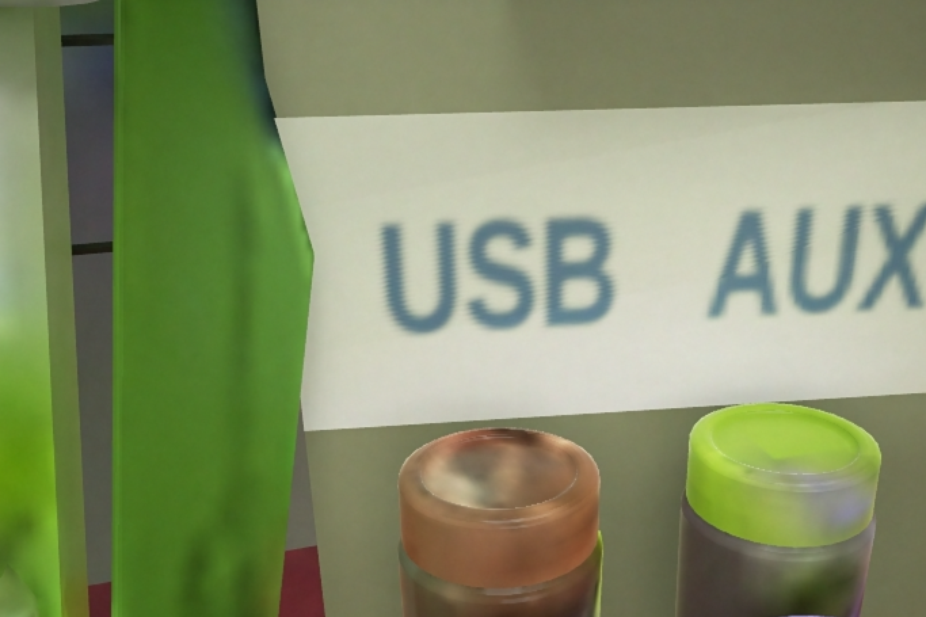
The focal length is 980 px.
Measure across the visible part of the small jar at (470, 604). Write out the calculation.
Actual size ≈ 4.0 cm
Endpoints: (401, 604), (600, 604)
Size in pixels = 600 − 401 = 199 px
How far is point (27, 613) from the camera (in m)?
0.167
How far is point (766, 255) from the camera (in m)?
0.221
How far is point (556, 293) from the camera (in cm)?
21.8
